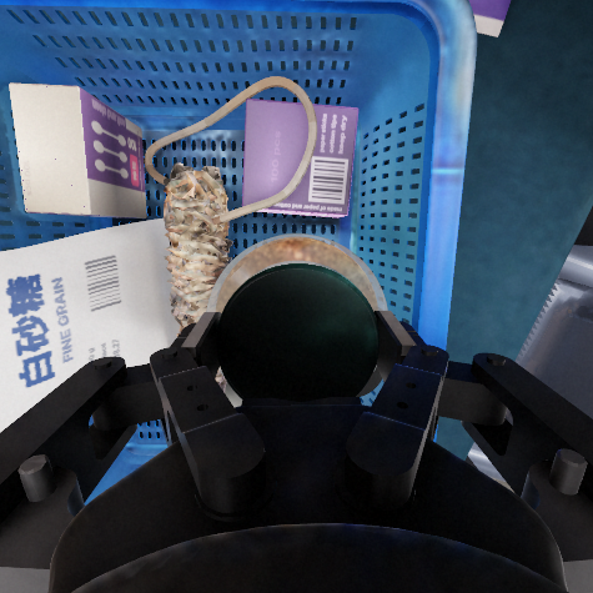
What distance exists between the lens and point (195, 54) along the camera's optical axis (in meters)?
0.19

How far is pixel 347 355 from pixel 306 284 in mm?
34

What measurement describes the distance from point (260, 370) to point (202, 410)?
0.07m

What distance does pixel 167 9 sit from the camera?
16.3cm

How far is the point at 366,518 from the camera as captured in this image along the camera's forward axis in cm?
5.7

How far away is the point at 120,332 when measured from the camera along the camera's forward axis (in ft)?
0.72

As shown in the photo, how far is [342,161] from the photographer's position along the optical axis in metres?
0.22

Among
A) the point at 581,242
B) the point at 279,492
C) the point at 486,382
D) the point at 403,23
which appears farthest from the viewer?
the point at 581,242

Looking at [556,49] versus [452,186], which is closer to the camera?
[452,186]

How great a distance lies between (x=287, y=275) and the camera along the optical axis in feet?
0.44

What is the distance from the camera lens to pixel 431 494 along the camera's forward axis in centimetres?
6.1

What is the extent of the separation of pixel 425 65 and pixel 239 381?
0.17 meters

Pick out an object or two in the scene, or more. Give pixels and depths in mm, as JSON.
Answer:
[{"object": "purple box", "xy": [280, 142], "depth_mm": 215}]

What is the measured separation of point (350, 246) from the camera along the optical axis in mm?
270

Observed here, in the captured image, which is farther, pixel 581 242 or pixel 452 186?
pixel 581 242

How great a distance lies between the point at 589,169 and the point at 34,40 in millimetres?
376

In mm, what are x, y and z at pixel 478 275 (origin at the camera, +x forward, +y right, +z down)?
(284, 150, -17)

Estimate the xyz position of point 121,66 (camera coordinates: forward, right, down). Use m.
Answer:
(0.202, -0.101, -0.133)
